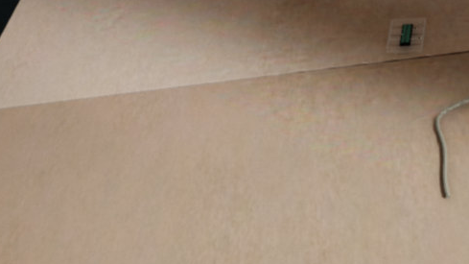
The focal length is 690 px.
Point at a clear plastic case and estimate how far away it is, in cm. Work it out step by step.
Location: (393, 39)
Edges: (388, 35), (424, 35)
Size in the image = 424 − 388 = 36 px
True size ≈ 4.6 cm
Distance from the camera = focal length × true size ÷ size in the image = 690 × 4.6 ÷ 36 = 88.2 cm
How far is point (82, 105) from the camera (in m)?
0.926
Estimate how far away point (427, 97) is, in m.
0.776
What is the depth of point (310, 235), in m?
0.687
